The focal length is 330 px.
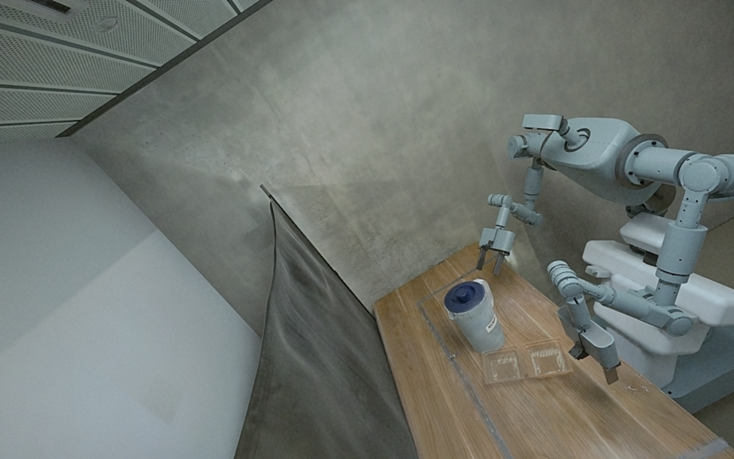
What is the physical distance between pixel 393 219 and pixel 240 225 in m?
0.817

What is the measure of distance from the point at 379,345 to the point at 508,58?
62.21 inches

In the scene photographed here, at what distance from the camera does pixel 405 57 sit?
1.554 metres

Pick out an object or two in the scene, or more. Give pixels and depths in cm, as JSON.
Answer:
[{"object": "pitcher", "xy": [476, 323], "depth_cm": 120.2}]

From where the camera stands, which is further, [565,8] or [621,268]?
[565,8]

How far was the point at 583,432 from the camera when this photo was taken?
0.934 m

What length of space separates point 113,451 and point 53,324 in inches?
15.93

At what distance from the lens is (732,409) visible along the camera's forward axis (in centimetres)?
145.6

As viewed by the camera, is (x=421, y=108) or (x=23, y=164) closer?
(x=23, y=164)

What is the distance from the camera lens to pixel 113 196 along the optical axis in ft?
4.899

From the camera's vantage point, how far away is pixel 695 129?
190.6cm

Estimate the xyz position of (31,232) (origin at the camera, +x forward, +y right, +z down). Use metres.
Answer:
(1.058, -1.083, 0.008)

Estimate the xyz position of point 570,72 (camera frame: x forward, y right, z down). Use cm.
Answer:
(169.2, 104.8, -80.9)

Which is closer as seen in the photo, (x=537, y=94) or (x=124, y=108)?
(x=124, y=108)

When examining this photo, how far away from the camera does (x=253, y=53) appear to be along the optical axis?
4.778 feet

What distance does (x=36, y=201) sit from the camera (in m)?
1.134

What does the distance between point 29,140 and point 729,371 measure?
2.851 m

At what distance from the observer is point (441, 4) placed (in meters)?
1.500
